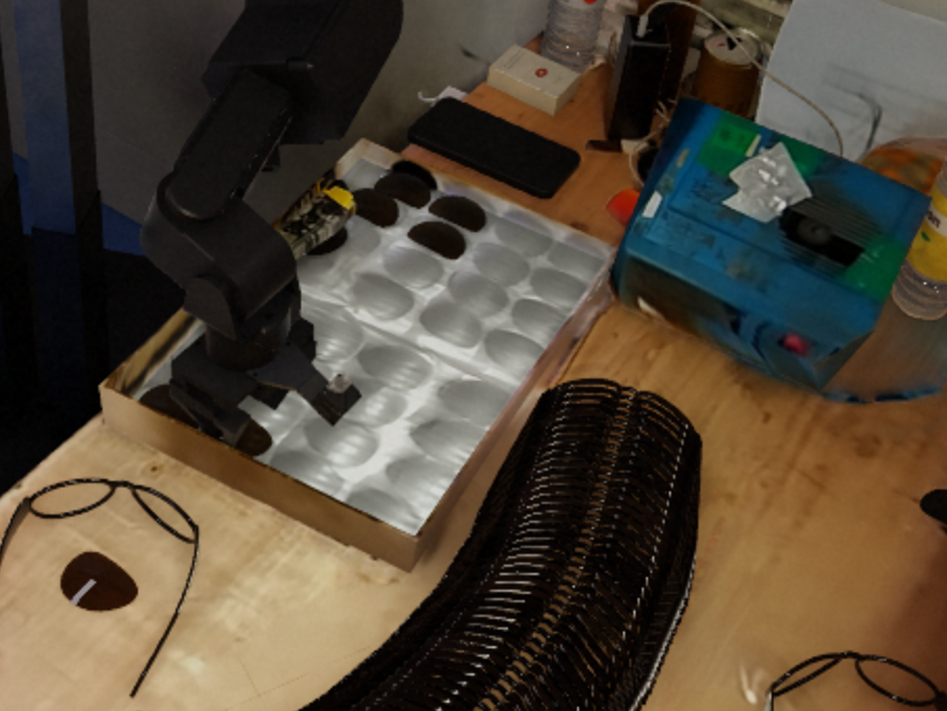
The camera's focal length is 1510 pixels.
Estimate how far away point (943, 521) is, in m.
1.299
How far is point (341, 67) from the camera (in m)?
1.205
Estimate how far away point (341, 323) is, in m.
1.356
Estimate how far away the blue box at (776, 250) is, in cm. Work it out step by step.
Real size: about 24.2 cm
Opposite edges: (642, 192), (886, 298)
Size in the image = sqrt((886 - 642)^2 + (298 - 192)^2) = 266 px
Depth = focal length * real size / size in the image = 1510 * 24.2 / 266 = 137.4 cm
